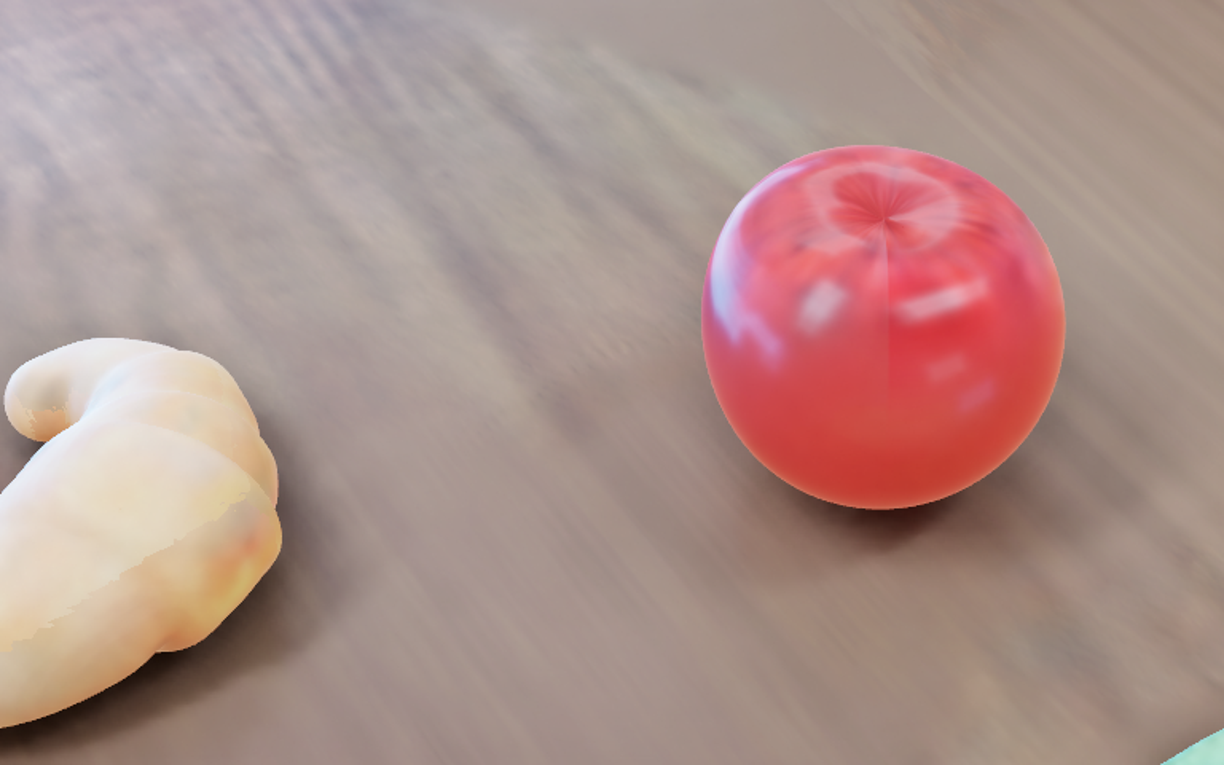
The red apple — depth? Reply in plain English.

It's about 292 mm away.

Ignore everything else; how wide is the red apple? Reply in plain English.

44 mm

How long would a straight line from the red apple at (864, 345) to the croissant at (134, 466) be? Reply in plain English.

About 88 mm, straight-line.

